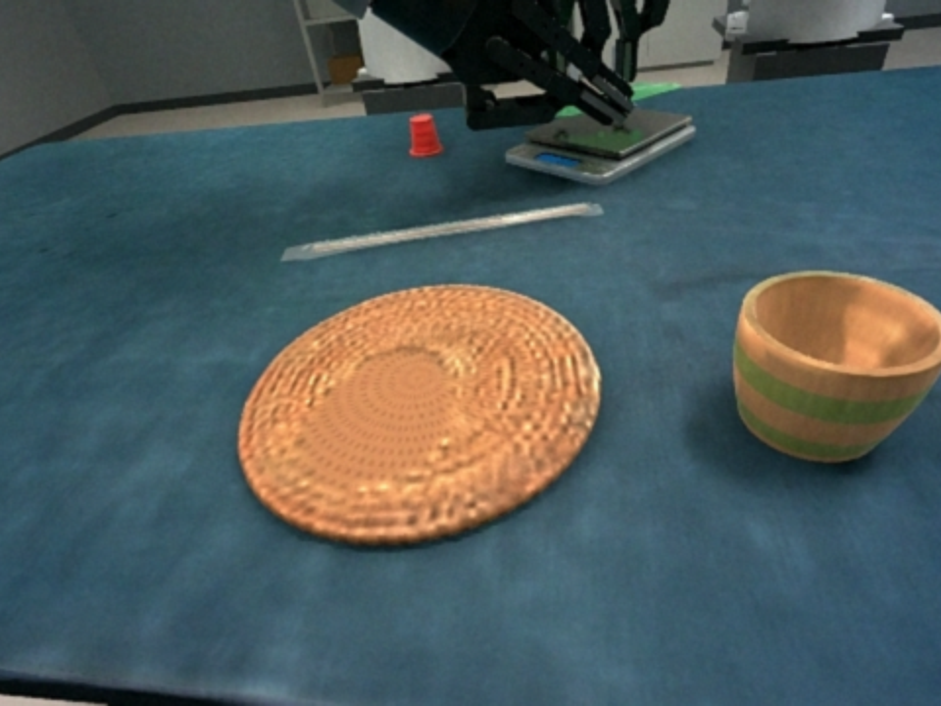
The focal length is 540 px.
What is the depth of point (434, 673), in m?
0.147
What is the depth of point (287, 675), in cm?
15.1
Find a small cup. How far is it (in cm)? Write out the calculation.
Pixel: (826, 344)
Opposite edges: (813, 460), (860, 274)
Span in pixels = √((860 - 813)² + (460 - 274)²) = 192 px
True span ≈ 6.8 cm
Depth = focal length × true span / span in pixels = 540 × 6.8 / 192 = 19.1 cm
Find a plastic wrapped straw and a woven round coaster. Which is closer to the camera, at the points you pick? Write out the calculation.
Plastic wrapped straw: pixel (442, 230), depth ≈ 35.8 cm
Woven round coaster: pixel (467, 436), depth ≈ 20.8 cm
Comparison: 20.8 < 35.8
Answer: woven round coaster
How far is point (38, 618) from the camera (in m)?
0.175
